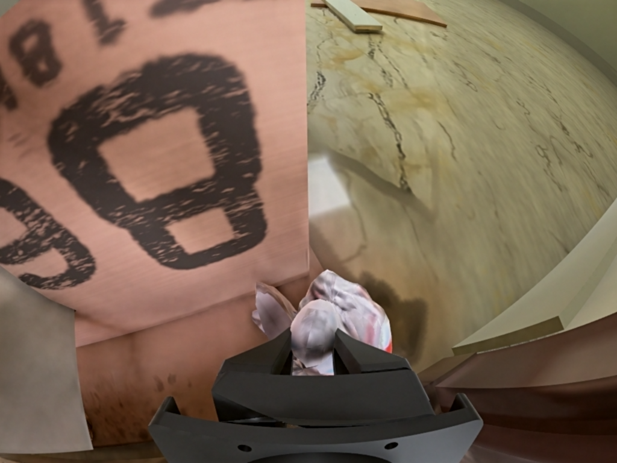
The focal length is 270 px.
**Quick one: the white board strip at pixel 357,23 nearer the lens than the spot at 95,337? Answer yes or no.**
no

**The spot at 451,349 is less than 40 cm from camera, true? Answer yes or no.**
yes

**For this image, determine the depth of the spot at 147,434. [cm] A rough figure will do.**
20 cm

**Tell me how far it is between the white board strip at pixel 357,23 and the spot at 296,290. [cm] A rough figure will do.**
85 cm

